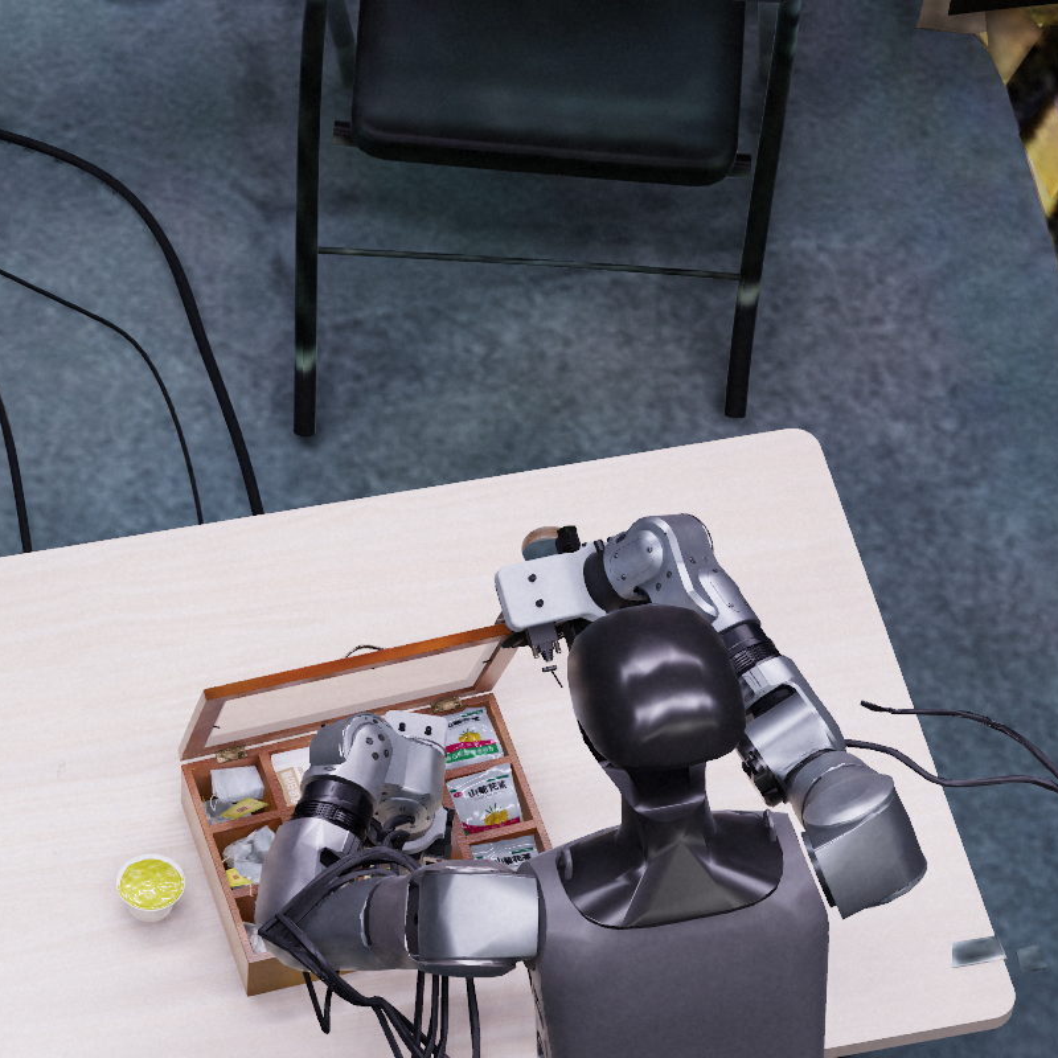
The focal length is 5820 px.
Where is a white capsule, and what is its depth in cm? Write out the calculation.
Pixel: (162, 888)
Opposite edges: (133, 858), (170, 911)
Size in the image = √((170 − 133)² + (911 − 858)²) = 65 px
Physical size ≈ 5.1 cm
Depth = focal length × physical size / size in the image = 5820 × 5.1 / 65 = 456.6 cm
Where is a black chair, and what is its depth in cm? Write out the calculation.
Pixel: (513, 56)
Opposite edges: (296, 218), (769, 218)
Size in the image = 769 − 296 = 473 px
Physical size ≈ 45.9 cm
Depth = focal length × physical size / size in the image = 5820 × 45.9 / 473 = 564.8 cm
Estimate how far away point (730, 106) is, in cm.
535.9
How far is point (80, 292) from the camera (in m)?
5.755
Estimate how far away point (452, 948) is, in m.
4.038
